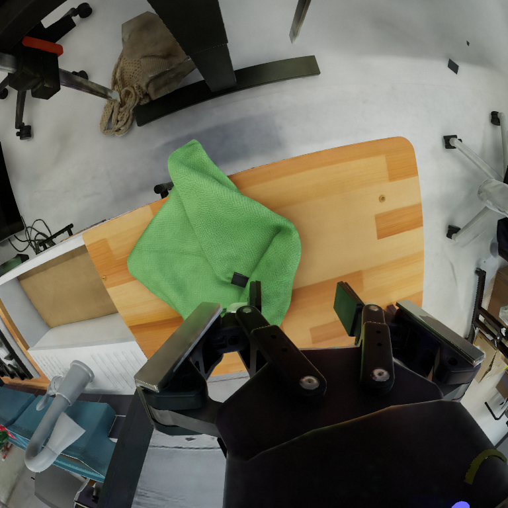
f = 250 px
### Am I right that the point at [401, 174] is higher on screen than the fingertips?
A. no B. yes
B. yes

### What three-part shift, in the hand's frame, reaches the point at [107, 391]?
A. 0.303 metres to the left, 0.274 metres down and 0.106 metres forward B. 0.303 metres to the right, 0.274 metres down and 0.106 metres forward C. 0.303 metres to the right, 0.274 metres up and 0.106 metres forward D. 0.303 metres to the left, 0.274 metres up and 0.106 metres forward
A. 0.303 metres to the left, 0.274 metres down and 0.106 metres forward

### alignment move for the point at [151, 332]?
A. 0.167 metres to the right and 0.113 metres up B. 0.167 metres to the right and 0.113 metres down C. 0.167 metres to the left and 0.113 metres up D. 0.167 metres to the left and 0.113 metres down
D. 0.167 metres to the left and 0.113 metres down

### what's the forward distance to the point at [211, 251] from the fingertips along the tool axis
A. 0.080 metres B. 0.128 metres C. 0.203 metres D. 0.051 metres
A. 0.080 metres

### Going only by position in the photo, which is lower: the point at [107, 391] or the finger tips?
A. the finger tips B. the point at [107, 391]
B. the point at [107, 391]

